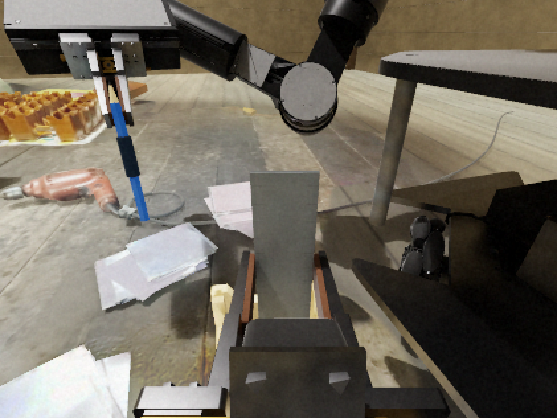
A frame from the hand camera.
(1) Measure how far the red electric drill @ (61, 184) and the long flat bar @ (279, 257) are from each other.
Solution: Best guess: 72.8 cm.
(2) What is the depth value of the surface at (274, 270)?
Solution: The surface at (274, 270) sits about 16.5 cm away.
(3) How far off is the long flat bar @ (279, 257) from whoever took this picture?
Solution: The long flat bar @ (279, 257) sits about 16.0 cm away.
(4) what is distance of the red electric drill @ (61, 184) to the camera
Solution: The depth is 68.2 cm.
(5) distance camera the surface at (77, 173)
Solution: Maybe 69.8 cm.
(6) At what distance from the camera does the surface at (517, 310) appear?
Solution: Somewhere near 25.7 cm.
